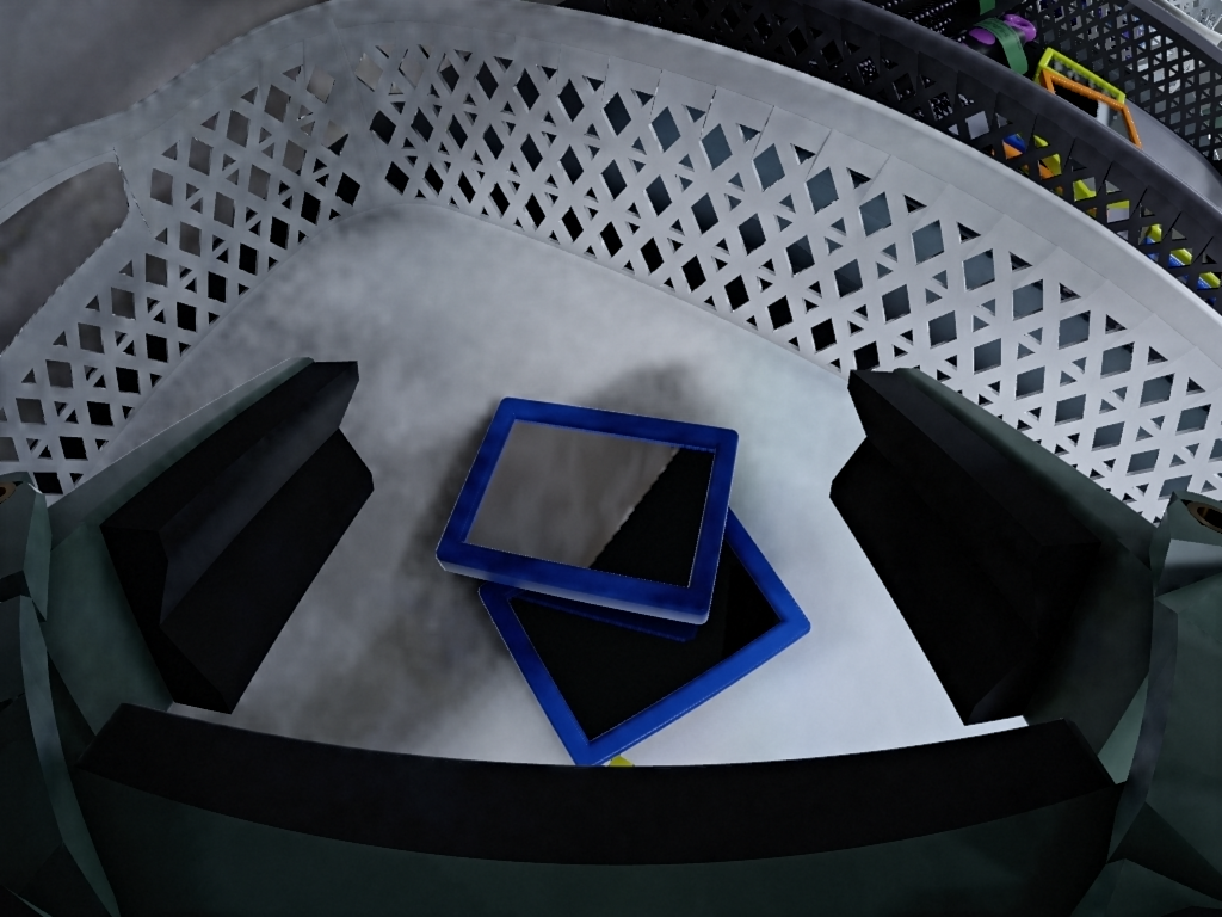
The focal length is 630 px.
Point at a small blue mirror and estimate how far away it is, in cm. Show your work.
Location: (539, 488)
Edges: (465, 480), (724, 528)
Apparent size = sqrt((724 - 465)**2 + (528 - 480)**2) = 263 px
True size ~ 5.2 cm
Distance from the camera = focal length * true size / apparent size = 630 * 5.2 / 263 = 12.5 cm
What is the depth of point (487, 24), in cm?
12.1
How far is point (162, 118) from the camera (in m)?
0.111
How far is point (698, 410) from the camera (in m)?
0.146
